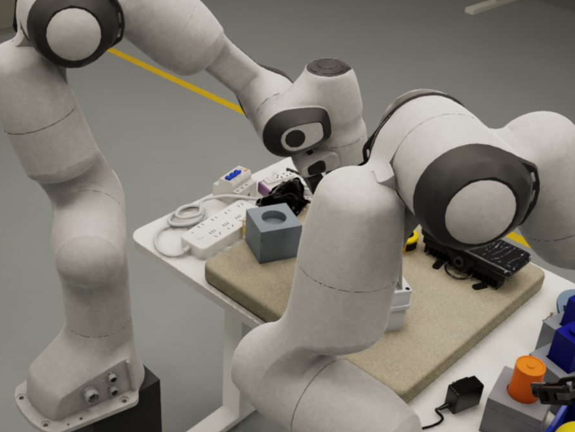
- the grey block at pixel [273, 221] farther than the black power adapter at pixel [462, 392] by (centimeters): 31
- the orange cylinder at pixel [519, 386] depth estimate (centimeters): 129
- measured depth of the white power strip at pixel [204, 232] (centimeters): 175
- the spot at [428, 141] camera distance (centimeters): 75
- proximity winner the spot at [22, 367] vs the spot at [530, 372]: spot at [530, 372]
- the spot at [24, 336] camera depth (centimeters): 252
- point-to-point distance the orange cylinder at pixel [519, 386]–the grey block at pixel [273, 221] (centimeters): 61
